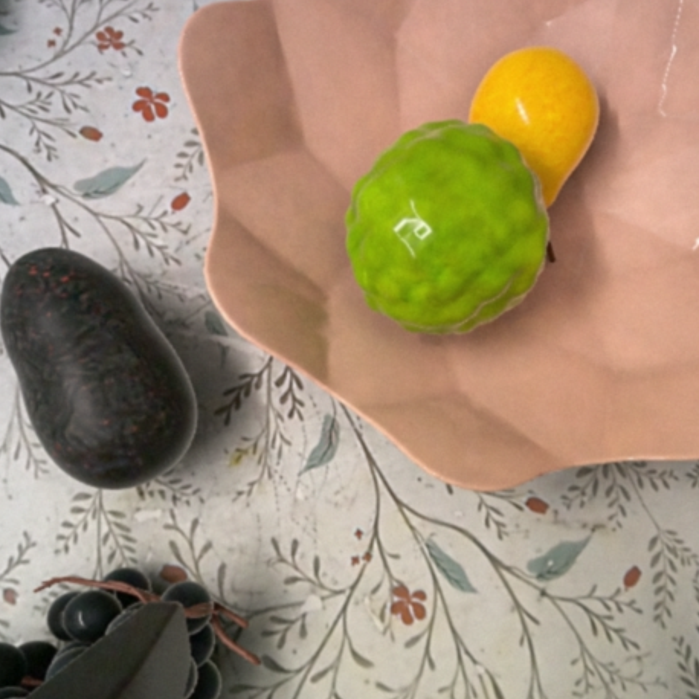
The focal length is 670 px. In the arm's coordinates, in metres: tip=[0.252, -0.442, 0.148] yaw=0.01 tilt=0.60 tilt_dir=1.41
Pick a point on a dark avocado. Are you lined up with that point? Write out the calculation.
Dark avocado: pixel (80, 391)
Where the gripper would land if lowered straight down: (356, 563)
Error right in the picture: about -0.094 m
Error up in the picture: about 0.058 m
Picture right, in the arm's axes = (cos(yaw), sin(yaw)) = (cos(0.01), sin(0.01)) = (1.000, 0.010)
Picture up, in the arm's axes = (-sin(yaw), cos(yaw)) = (-0.010, 1.000)
Move = error right * picture right + error up * picture up = -0.094 * (1.000, 0.010) + 0.058 * (-0.010, 1.000) = (-0.095, 0.057) m
Target = tip + move = (0.252, -0.442) + (-0.095, 0.057) = (0.157, -0.385) m
Distance to move = sqrt((-0.095)^2 + 0.057^2) = 0.111 m
Lined up (within 0.02 m)? 0.111 >= 0.02, so no
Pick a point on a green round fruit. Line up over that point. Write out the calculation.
Green round fruit: pixel (463, 217)
Where the gripper would land if lowered straight down: (356, 563)
Error right in the picture: about 0.029 m
Error up in the picture: about 0.115 m
Picture right, in the arm's axes = (cos(yaw), sin(yaw)) = (cos(0.01), sin(0.01)) = (1.000, 0.010)
Picture up, in the arm's axes = (-sin(yaw), cos(yaw)) = (-0.010, 1.000)
Move = error right * picture right + error up * picture up = 0.029 * (1.000, 0.010) + 0.115 * (-0.010, 1.000) = (0.028, 0.115) m
Target = tip + move = (0.252, -0.442) + (0.028, 0.115) = (0.280, -0.327) m
Distance to move = sqrt(0.028^2 + 0.115^2) = 0.118 m
Lined up to begin with (within 0.02 m)? 0.118 >= 0.02, so no
